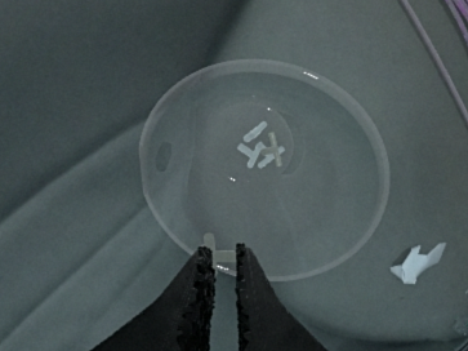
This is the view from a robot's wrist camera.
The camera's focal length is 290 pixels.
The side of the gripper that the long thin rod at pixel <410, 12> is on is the right.
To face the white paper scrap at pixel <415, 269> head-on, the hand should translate 12.9 cm to the right and 7.5 cm down.
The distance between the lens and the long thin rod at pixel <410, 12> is 11.2 cm.
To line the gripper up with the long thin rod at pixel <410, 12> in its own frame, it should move 8.8 cm to the right and 8.5 cm up.
